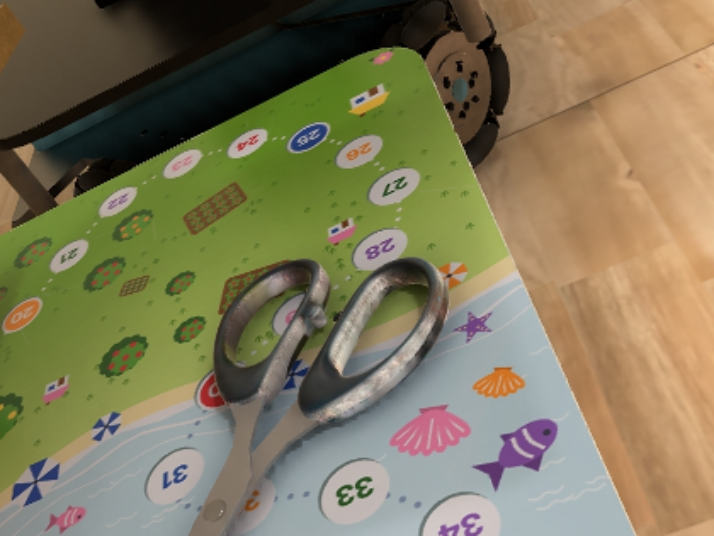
What depth would a depth sensor at the camera report for the spot at pixel 284,395?
29.6 cm
The spot at pixel 442,339 — depth?
28.4 cm
Which of these is closer to the viewer: the spot at pixel 600,171 or the spot at pixel 475,482?
the spot at pixel 475,482
Let me know the depth of the spot at pixel 614,533.
21.5 cm
What depth does the camera see the spot at pixel 611,210 at?
73.9 cm
